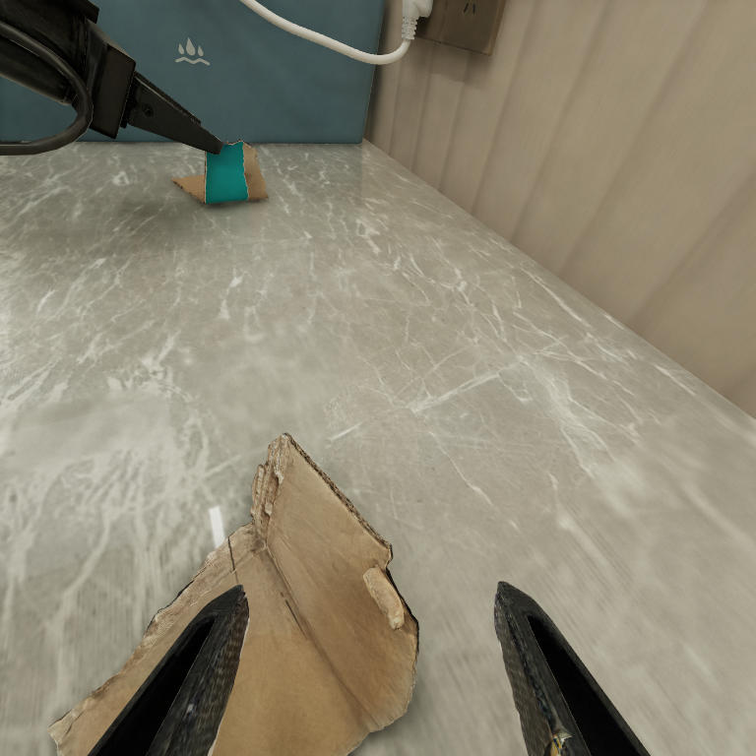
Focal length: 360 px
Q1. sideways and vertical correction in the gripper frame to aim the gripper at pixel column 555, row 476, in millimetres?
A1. It's 97 millimetres right and 29 millimetres down.

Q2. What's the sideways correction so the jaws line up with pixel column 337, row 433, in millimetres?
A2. I'd say 20 millimetres left.

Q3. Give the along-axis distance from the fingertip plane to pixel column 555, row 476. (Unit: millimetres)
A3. Pixel column 555, row 476 is 102 millimetres ahead.

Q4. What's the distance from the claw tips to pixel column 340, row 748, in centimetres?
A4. About 6.3 centimetres.

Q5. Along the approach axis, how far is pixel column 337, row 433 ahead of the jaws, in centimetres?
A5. About 11.0 centimetres.

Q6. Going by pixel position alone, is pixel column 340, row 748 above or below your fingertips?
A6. In the image, pixel column 340, row 748 is below the fingertips.

